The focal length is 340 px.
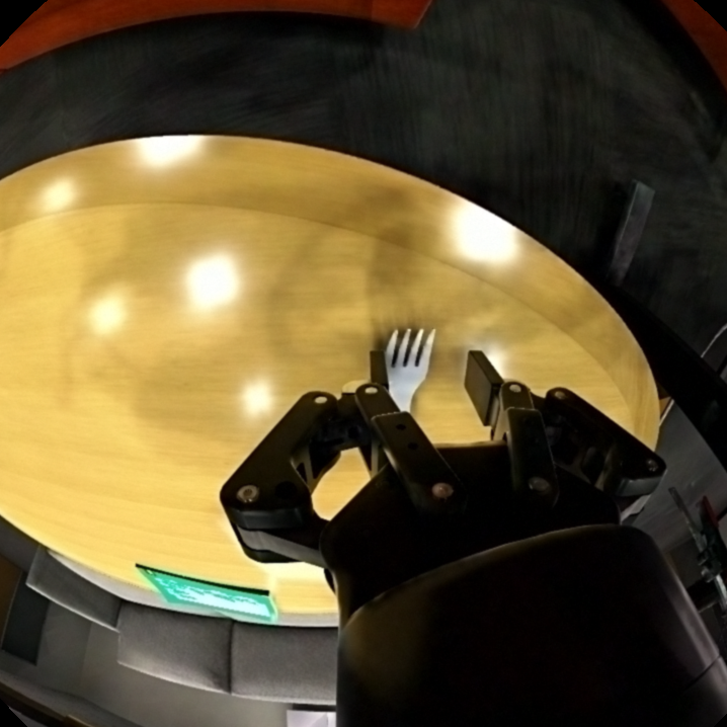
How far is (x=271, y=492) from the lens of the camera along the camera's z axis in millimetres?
79

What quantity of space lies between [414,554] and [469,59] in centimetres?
74.6

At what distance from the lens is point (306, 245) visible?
138 millimetres

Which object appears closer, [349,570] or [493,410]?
[349,570]

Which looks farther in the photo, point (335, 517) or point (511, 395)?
point (511, 395)

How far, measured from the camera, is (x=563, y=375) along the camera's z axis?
7.33 inches

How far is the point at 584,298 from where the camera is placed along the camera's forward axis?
15.4 centimetres

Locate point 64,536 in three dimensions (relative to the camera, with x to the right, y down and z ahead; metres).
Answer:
(-0.530, 0.297, 0.376)

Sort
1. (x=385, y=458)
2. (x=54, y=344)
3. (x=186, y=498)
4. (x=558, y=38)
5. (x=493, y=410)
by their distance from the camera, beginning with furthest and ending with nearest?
(x=558, y=38) → (x=186, y=498) → (x=54, y=344) → (x=493, y=410) → (x=385, y=458)

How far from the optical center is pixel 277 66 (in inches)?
17.44

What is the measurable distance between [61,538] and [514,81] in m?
1.220

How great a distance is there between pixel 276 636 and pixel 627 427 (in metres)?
1.537

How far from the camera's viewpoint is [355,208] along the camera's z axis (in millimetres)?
129

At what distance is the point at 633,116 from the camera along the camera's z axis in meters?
0.459

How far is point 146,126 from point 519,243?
2.459ft

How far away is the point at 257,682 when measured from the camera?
3.041 feet

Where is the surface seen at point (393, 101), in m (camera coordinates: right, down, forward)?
(0.052, -0.486, 0.499)
